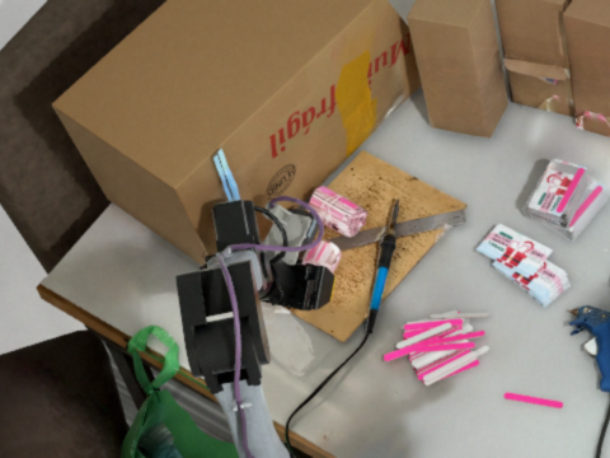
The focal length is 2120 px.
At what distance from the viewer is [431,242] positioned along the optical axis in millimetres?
2993

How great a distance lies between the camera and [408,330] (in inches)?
114.40

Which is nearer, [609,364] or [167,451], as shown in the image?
[609,364]

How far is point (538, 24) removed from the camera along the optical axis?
9.664 feet

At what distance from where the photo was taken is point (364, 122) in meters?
3.08

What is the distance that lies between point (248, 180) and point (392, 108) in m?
0.32

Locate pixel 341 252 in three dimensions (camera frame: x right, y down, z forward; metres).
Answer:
(0.051, 0.033, 3.011)

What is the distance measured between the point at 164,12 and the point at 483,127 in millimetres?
492

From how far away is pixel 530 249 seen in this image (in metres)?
2.94

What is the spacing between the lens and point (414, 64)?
310.1 cm

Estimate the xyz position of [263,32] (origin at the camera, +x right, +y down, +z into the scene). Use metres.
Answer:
(-0.056, -0.268, 2.903)

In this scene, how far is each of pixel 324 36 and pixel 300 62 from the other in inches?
2.11

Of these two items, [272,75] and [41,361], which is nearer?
[272,75]

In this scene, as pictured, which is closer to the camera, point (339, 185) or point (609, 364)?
point (609, 364)

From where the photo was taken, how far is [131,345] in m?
3.00

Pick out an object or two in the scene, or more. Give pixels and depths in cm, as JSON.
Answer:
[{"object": "green bag", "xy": [153, 435], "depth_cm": 312.0}, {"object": "brown box", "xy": [460, 88], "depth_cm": 301.2}, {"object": "blue glue gun", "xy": [603, 328], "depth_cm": 283.3}]

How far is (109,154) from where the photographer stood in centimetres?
288.4

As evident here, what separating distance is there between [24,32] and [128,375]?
2.184 ft
